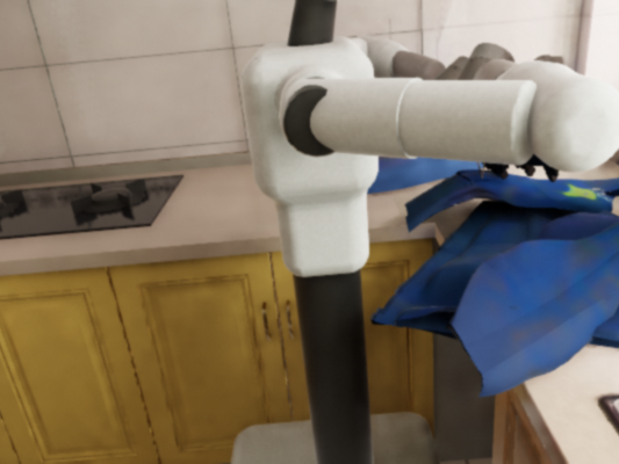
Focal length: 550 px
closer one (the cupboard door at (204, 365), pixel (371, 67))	pixel (371, 67)
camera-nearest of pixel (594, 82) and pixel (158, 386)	pixel (594, 82)
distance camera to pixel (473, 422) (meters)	1.60
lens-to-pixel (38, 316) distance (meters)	1.43
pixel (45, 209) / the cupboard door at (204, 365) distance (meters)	0.67
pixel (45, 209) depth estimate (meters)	1.64
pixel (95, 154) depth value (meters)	1.90
